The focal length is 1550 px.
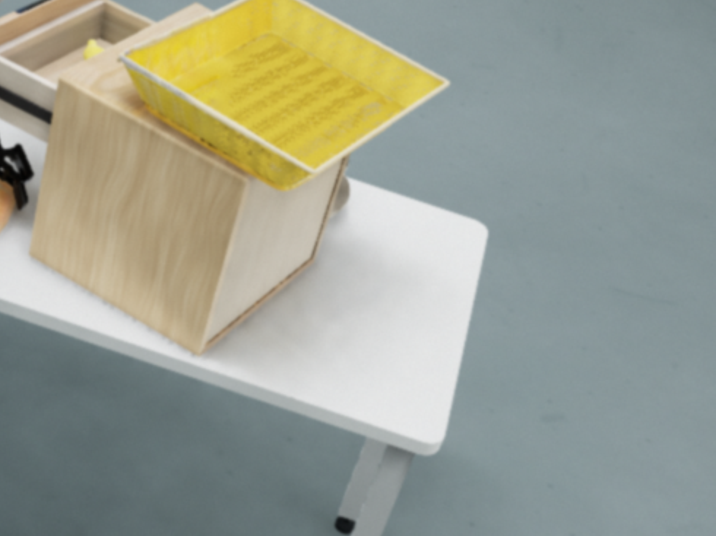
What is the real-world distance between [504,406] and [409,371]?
122.8 centimetres

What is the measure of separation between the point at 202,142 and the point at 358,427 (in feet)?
1.577

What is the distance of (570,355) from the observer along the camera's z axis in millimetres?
3747

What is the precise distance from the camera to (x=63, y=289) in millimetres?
2271

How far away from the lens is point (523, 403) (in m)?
3.556

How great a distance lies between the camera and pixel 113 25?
241.4 cm

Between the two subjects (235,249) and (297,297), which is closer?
(235,249)

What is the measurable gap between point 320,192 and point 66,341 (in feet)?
3.776

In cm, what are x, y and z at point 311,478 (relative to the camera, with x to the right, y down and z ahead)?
(-9.5, 43.4, 318.1)

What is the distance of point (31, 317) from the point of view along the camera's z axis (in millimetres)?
2228

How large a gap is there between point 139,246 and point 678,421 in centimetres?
185.9

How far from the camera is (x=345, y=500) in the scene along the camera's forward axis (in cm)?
304.3

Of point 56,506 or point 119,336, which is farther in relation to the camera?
point 56,506

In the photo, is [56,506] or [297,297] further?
[56,506]

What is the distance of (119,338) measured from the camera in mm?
2221

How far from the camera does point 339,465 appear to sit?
3234 mm

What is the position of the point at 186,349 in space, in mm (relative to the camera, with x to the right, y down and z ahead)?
(-250, 119, 2241)
